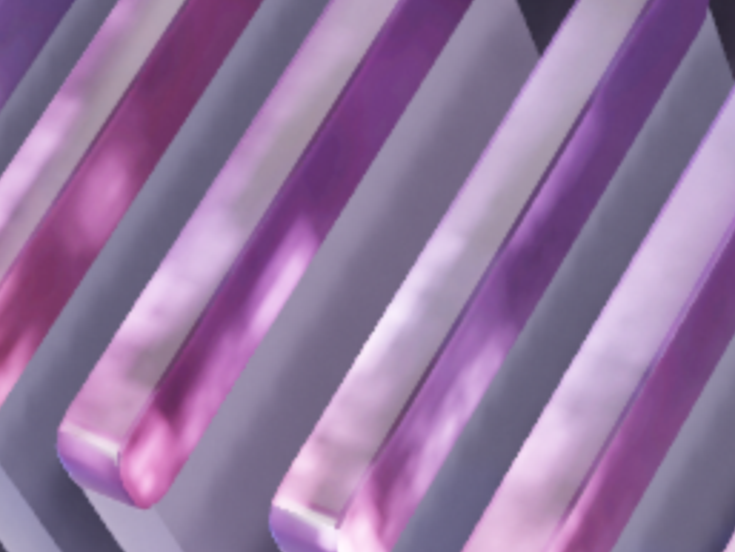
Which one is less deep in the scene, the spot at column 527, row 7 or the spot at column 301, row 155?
the spot at column 301, row 155
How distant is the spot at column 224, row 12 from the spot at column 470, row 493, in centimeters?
6.3cm
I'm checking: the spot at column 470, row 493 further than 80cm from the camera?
no
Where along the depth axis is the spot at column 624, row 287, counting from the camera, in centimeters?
36.5cm
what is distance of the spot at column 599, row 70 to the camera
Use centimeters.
38.1cm
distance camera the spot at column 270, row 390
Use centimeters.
39.2cm
